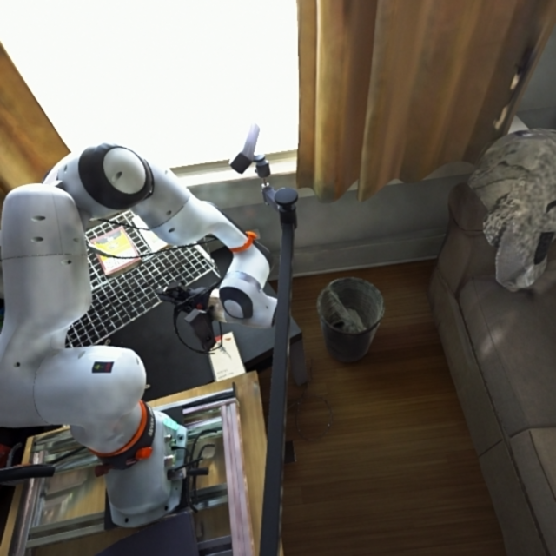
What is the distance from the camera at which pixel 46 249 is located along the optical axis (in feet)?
1.67

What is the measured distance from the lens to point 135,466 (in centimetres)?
69.6

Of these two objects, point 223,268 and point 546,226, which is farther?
point 223,268

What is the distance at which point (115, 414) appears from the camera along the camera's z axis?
1.728ft

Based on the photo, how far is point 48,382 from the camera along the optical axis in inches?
19.93

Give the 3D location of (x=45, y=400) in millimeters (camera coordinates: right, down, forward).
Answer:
(-318, 168, 504)

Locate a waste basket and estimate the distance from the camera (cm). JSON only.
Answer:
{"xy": [340, 305], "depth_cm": 171.6}

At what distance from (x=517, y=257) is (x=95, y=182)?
4.139 feet

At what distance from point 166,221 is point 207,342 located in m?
0.40

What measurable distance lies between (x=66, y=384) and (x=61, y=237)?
0.20 metres

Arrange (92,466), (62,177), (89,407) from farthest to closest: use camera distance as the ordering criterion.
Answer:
1. (92,466)
2. (62,177)
3. (89,407)

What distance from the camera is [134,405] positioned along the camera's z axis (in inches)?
21.34

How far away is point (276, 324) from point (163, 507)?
1.546ft

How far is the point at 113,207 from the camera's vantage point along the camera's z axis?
568mm

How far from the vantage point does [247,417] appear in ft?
2.86

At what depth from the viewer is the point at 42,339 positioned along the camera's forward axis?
1.764 feet

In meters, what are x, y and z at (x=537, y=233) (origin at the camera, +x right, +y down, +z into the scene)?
(0.833, -0.144, 1.181)

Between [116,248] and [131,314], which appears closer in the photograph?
[116,248]
